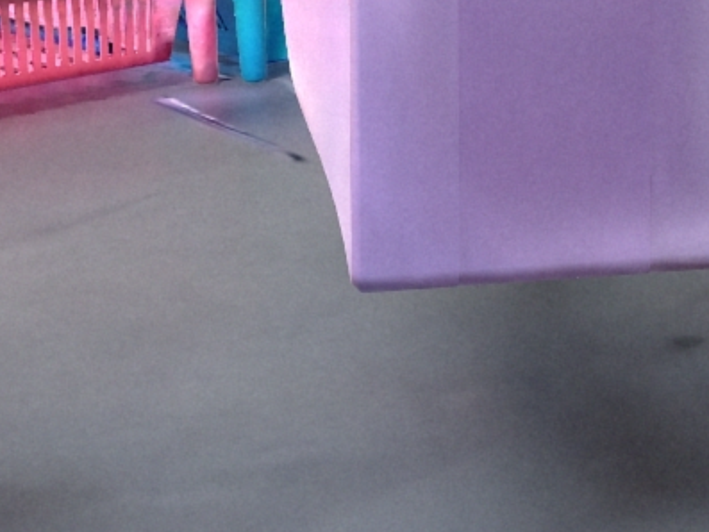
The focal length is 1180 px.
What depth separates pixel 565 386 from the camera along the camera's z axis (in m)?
0.306

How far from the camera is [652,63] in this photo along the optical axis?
0.537ft

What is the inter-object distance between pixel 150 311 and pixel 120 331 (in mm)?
15

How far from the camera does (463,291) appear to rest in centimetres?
36.4

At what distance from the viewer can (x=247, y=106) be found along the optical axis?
57.5 cm

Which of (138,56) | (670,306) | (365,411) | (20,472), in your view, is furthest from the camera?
(138,56)

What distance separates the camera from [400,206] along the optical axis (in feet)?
0.548

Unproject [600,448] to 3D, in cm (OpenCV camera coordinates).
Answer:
(5.8, 4.3, 27.7)

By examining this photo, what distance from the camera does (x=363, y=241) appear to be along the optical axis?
168 millimetres

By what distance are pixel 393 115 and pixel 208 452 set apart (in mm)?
140

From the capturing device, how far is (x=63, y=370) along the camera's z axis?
12.67 inches

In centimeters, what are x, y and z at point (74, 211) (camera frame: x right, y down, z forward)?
(-10.4, -2.0, 44.1)

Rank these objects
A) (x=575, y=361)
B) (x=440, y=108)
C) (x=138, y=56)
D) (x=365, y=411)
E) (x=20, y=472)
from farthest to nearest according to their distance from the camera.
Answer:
1. (x=138, y=56)
2. (x=575, y=361)
3. (x=365, y=411)
4. (x=20, y=472)
5. (x=440, y=108)

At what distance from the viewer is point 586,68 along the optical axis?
0.163 meters

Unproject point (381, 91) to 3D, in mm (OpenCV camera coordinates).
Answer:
(4, -24, 162)

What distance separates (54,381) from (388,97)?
184mm

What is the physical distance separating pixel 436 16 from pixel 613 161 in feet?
0.106

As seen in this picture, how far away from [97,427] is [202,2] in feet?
1.151

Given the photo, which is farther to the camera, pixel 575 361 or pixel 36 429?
pixel 575 361

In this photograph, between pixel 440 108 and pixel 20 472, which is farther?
pixel 20 472

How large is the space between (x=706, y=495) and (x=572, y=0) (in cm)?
13.9

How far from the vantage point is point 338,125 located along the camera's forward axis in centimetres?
18.7
